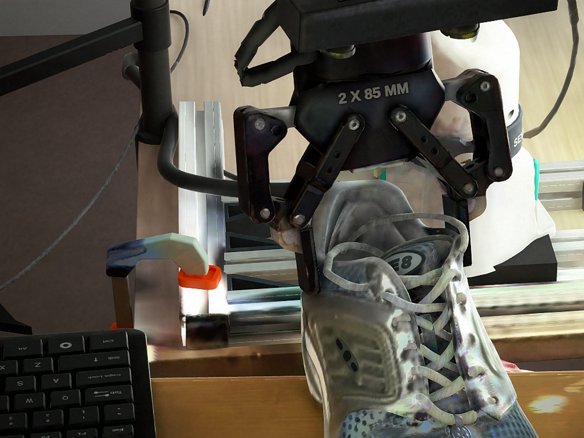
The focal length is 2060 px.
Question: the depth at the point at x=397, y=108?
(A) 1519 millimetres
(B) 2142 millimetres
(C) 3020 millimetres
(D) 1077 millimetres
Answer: (D)

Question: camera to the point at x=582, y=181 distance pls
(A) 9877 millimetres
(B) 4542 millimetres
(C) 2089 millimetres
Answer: (C)

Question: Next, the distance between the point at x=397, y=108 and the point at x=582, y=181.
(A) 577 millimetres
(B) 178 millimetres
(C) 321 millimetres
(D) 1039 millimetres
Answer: (D)

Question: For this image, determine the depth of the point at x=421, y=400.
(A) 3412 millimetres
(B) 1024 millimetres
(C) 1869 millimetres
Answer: (B)

